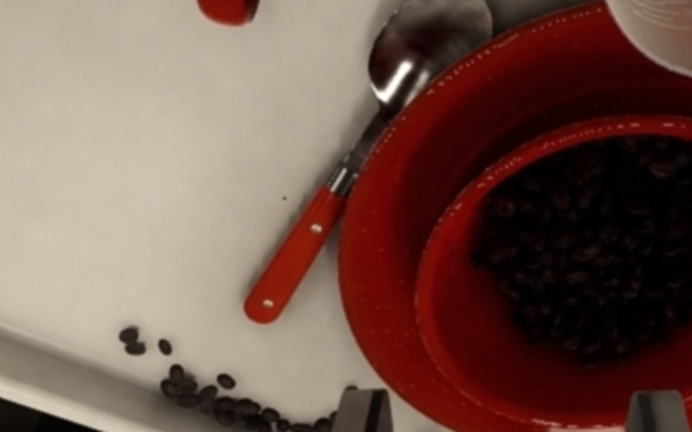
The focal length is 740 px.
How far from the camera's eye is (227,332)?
38.7cm

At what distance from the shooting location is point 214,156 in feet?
1.082

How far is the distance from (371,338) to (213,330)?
86 mm

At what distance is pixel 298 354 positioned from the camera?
15.45 inches

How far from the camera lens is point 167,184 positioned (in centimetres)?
34.0

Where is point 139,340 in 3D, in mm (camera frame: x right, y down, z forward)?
(-100, 64, 394)

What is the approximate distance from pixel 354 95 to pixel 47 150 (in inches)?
5.05

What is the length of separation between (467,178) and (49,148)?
0.563 feet

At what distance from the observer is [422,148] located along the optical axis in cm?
29.4

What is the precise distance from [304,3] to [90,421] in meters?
0.236

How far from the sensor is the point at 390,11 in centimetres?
28.7

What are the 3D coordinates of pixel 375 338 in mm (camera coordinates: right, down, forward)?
(15, 58, 350)

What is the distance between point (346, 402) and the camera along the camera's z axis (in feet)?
0.367

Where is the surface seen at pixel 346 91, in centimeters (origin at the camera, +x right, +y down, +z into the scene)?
(0.2, -4.9, 30.7)

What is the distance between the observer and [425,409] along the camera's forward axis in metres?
0.374

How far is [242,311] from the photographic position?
378mm
